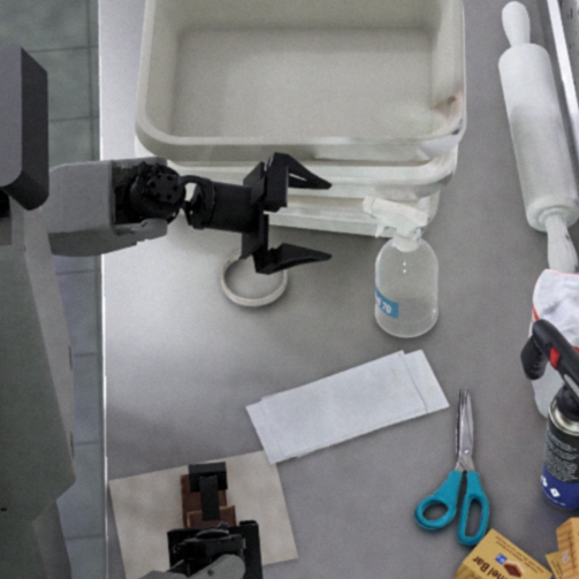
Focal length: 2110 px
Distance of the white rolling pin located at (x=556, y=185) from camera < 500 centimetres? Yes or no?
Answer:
Yes
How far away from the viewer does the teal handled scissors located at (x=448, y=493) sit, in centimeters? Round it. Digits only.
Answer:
254
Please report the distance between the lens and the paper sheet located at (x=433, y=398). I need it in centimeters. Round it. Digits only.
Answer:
264
